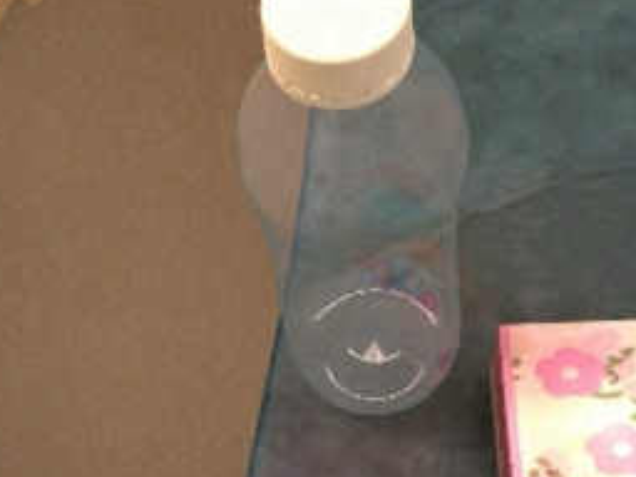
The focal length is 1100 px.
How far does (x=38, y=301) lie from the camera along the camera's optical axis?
1.221 meters

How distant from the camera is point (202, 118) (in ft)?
4.325

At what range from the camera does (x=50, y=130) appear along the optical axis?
1328 mm

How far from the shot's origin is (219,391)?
1154 millimetres

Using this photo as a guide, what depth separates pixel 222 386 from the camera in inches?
45.53

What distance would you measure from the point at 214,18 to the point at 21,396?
53.1 centimetres

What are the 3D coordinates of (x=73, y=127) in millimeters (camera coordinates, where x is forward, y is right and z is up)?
(1327, -296, 134)

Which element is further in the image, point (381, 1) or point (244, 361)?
point (244, 361)

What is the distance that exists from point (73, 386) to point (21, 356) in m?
0.072

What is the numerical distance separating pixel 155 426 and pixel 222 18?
53.4 cm

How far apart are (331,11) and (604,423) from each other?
0.504 ft

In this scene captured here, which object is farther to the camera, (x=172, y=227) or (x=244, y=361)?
(x=172, y=227)

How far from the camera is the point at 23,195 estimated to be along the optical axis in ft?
4.226

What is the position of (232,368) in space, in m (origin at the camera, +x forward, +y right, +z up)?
(1.165, -0.091, -0.139)

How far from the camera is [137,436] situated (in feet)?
3.734

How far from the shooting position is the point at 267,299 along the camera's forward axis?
120.0cm

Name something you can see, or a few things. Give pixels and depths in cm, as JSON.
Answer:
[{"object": "clear plastic bottle", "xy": [378, 192], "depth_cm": 23.7}]

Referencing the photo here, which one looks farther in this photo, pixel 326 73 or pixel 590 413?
pixel 590 413
